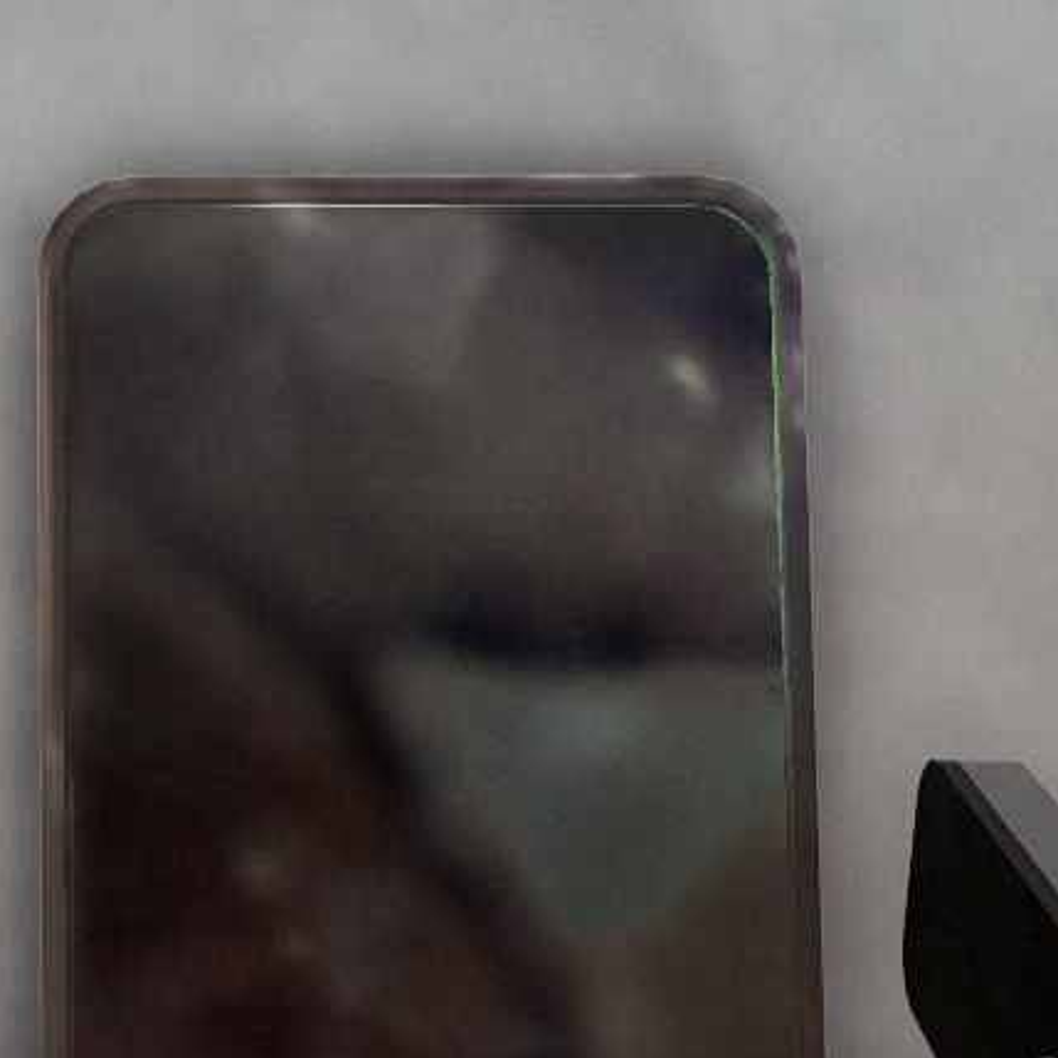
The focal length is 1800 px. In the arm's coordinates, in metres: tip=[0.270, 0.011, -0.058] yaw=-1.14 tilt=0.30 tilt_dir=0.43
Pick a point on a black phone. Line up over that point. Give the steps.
Black phone: pixel (292, 585)
Spot straight below the gripper: (410, 809)
Error right in the picture ~ -0.011 m
Error up in the picture ~ 0.021 m
Picture right, in the arm's axes = (cos(yaw), sin(yaw)) = (cos(-1.14), sin(-1.14)) = (0.418, -0.909)
Picture up, in the arm's axes = (-sin(yaw), cos(yaw)) = (0.909, 0.418)
Move = error right * picture right + error up * picture up = -0.011 * (0.418, -0.909) + 0.021 * (0.909, 0.418) = (0.014, 0.019) m
Target = tip + move = (0.270, 0.011) + (0.014, 0.019) = (0.284, 0.030) m
Length of the move = sqrt(0.014**2 + 0.019**2) = 0.024 m
Lined up before the move (within 0.02 m)? 0.024 >= 0.02, so no
